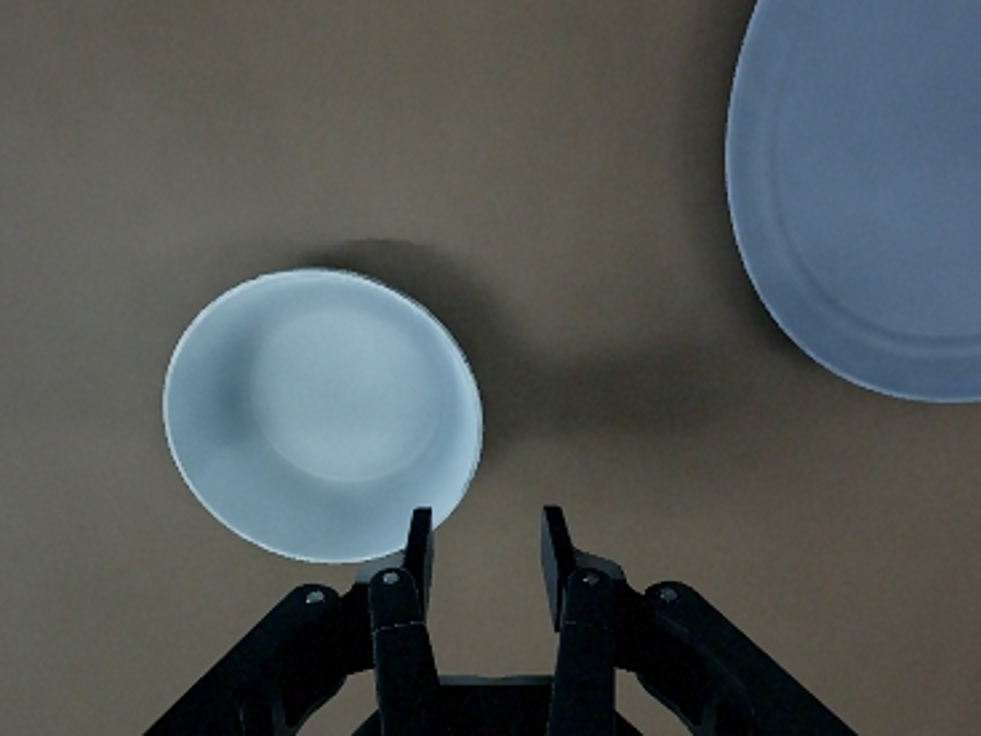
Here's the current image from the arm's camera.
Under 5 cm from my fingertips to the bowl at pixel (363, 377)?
no
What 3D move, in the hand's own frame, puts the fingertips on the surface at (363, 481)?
5.6 cm left, 1.8 cm down and 6.8 cm forward
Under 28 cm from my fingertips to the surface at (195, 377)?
yes
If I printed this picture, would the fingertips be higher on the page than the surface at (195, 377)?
no
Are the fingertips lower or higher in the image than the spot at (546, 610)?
higher
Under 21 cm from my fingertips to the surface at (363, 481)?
yes
